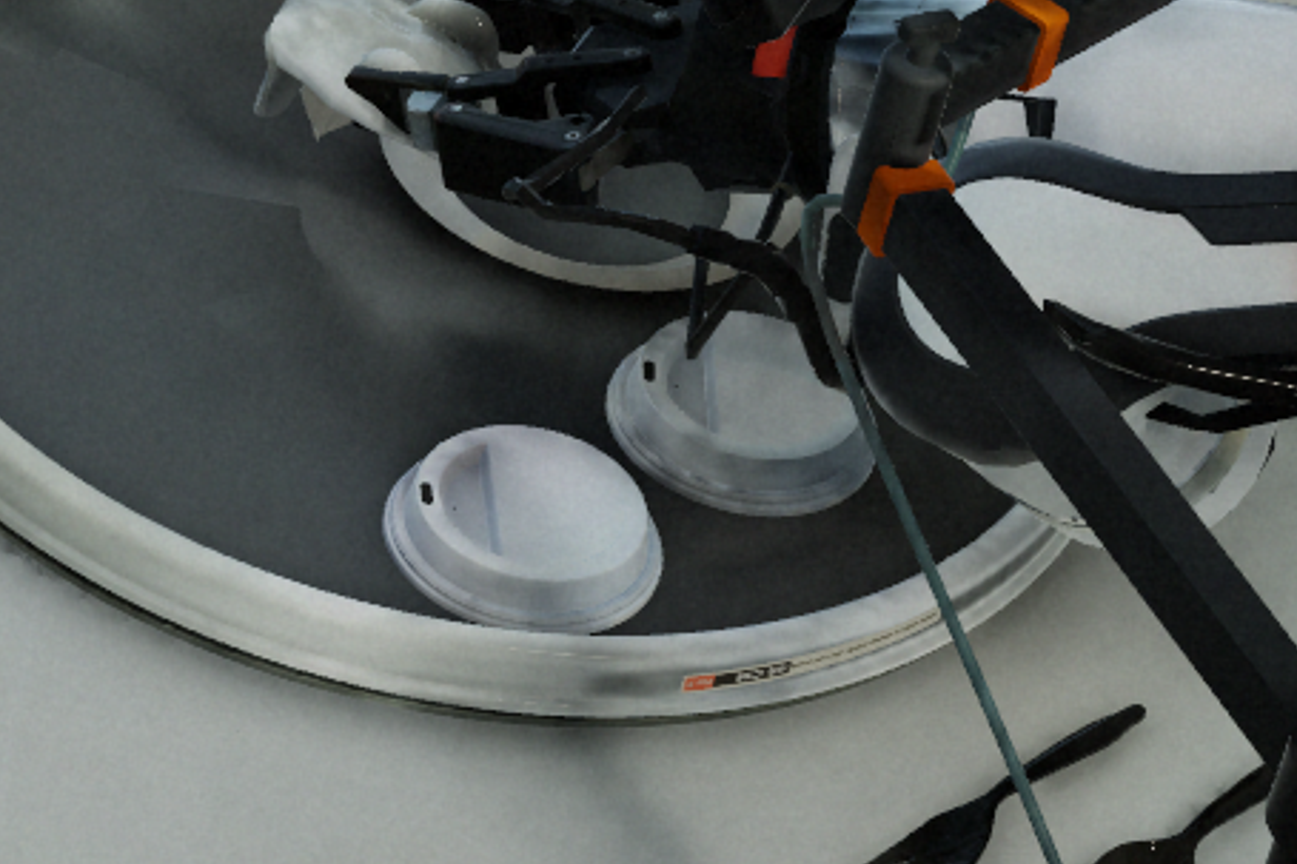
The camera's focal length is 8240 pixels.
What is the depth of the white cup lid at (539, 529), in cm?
270.7
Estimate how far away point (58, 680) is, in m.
2.62
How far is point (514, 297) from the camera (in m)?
2.78
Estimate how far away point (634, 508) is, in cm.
267.8
